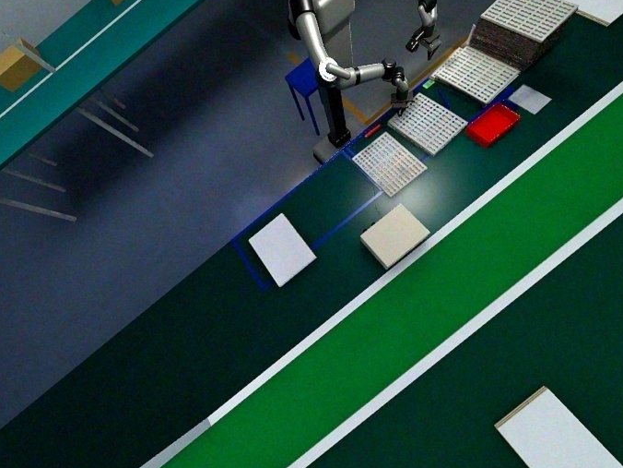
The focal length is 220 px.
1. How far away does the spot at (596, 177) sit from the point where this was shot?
891 millimeters
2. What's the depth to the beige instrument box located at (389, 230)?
977 millimeters
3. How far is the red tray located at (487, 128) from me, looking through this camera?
1068 millimeters
